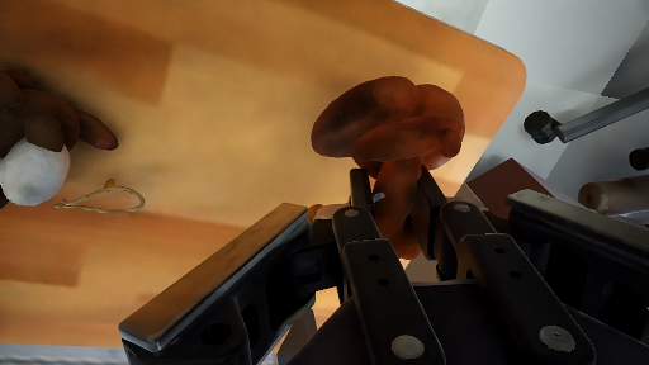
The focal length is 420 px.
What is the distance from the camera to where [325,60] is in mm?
190

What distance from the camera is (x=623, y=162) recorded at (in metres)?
1.162

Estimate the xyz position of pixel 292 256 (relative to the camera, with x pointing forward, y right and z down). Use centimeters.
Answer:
(11.7, -0.9, 2.1)

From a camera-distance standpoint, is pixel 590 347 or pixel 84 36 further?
pixel 84 36

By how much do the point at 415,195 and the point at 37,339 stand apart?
0.796 ft

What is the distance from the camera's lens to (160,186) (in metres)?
0.209

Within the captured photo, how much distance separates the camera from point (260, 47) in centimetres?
18.0

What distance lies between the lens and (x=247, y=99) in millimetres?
193

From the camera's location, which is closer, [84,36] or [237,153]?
[84,36]

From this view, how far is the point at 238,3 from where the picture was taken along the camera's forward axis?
168 mm

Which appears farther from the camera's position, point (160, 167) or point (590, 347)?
point (160, 167)

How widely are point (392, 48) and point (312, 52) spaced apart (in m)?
0.038

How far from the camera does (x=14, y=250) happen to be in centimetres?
21.1

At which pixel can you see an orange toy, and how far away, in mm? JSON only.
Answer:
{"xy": [389, 118], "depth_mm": 156}

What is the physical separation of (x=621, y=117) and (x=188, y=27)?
100.9 centimetres

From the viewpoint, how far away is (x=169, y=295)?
8.7 centimetres

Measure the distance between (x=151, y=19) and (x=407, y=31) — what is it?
0.109 meters

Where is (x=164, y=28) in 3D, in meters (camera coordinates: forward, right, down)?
(0.167, -0.064, -0.061)
